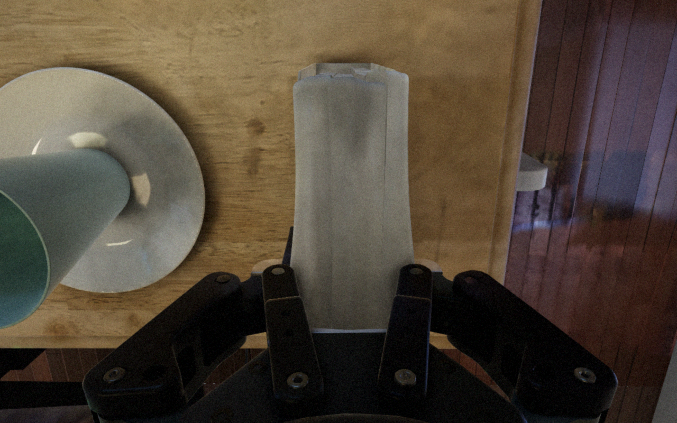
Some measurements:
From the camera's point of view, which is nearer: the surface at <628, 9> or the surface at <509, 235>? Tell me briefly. The surface at <509, 235>, by the look of it.
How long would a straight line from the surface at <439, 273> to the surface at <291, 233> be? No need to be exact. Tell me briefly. Around 6 centimetres.
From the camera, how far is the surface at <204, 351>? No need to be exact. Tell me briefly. Roughly 15 centimetres.
